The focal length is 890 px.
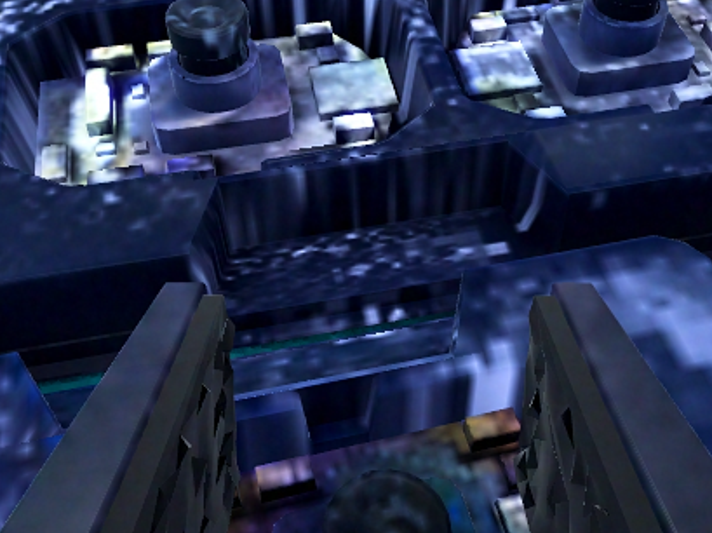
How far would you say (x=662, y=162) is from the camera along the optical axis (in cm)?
14.6

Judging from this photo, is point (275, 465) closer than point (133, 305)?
Yes

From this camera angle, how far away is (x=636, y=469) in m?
0.059

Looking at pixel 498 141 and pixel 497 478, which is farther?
pixel 498 141

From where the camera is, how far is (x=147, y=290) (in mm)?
139

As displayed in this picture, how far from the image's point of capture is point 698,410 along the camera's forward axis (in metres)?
0.118

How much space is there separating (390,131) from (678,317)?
71 millimetres

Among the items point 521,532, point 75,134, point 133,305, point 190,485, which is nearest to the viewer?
point 190,485

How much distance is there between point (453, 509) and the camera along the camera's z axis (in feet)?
0.368

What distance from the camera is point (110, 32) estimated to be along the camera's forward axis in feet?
0.583

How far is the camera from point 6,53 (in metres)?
0.167

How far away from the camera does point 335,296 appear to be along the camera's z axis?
14.9 cm

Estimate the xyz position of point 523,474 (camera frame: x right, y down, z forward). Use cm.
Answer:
(1.7, 2.1, 9.0)

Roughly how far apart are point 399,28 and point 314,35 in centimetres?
1.7

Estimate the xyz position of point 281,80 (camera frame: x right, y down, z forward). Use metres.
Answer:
(-0.014, -0.034, 0.164)

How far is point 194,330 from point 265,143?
8.7 cm
